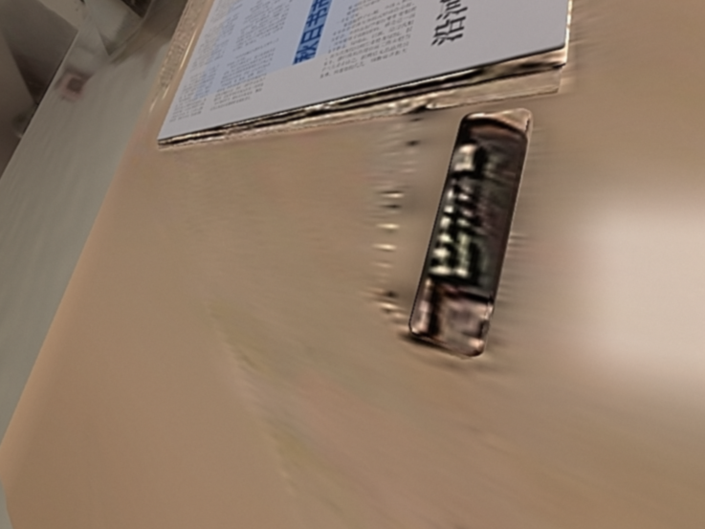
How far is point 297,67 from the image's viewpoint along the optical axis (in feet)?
0.531

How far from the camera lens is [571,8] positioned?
101mm

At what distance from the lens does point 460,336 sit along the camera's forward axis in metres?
0.089

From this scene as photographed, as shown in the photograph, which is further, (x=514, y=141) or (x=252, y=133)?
(x=252, y=133)

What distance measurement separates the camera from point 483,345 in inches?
3.48

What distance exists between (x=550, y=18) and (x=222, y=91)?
0.651ft

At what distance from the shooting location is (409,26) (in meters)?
0.129

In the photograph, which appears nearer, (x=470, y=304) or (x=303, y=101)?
(x=470, y=304)

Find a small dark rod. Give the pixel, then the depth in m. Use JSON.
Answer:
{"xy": [474, 204], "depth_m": 0.094}

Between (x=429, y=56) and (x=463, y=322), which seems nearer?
(x=463, y=322)

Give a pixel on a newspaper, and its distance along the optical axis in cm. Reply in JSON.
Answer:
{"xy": [297, 53], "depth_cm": 16.6}

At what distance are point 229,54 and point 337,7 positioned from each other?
10.5 cm

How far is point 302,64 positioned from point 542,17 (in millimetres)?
117

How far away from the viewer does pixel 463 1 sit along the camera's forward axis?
0.389ft

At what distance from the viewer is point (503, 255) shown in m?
0.091

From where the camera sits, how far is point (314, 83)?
0.151 metres

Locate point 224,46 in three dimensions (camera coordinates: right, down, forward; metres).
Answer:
(-0.108, -0.183, 0.217)

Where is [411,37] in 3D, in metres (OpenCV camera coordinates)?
(0.027, -0.104, 0.127)

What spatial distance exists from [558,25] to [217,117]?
0.193 m
